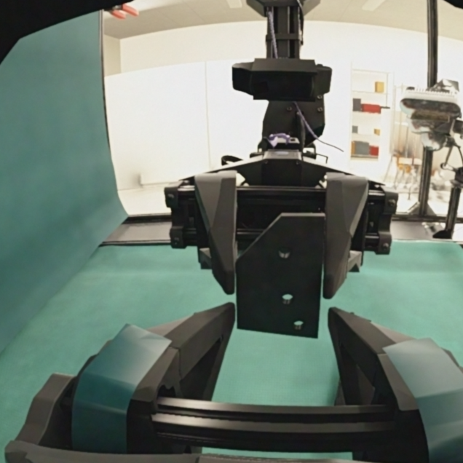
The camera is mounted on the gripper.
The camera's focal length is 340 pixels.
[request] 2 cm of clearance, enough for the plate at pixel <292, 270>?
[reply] no
